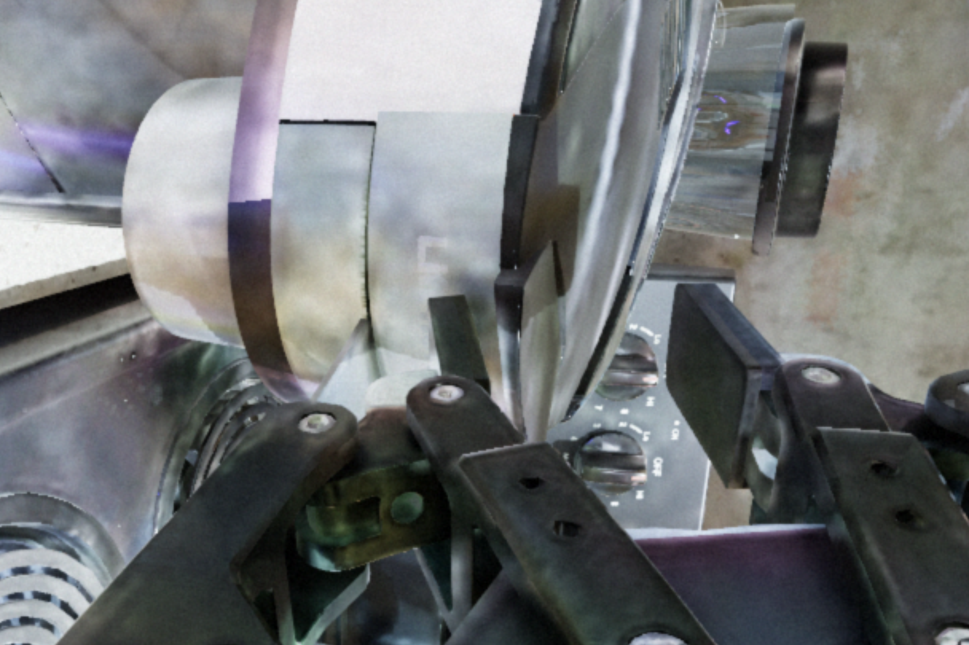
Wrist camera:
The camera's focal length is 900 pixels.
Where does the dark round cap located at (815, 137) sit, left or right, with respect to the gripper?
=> Right.
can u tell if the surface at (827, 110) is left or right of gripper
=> Right.
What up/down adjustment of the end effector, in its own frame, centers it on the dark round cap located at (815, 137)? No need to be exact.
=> 4 centimeters down.
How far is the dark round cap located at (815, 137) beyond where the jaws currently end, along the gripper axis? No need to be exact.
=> About 36 centimeters.
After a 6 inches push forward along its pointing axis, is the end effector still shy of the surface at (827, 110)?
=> Yes.
